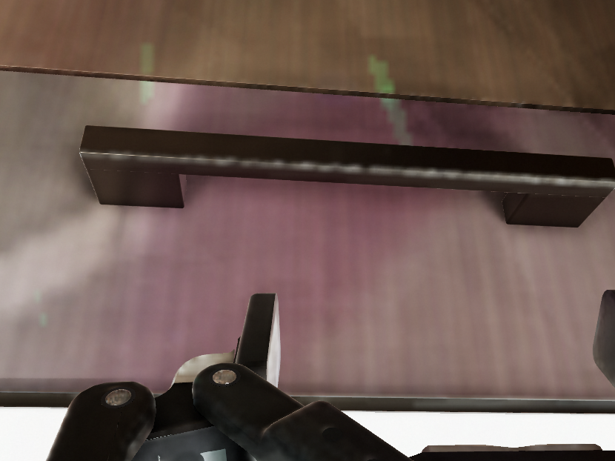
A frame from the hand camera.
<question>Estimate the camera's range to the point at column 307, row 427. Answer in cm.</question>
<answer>Roughly 9.1 cm</answer>
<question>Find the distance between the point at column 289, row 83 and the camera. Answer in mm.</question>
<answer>Roughly 290 mm</answer>
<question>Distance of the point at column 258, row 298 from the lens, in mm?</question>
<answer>Roughly 150 mm</answer>
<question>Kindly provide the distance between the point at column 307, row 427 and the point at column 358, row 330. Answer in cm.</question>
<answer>Roughly 13.9 cm</answer>
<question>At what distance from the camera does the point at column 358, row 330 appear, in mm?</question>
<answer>Roughly 228 mm</answer>
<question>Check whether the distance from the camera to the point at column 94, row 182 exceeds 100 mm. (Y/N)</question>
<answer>Y</answer>
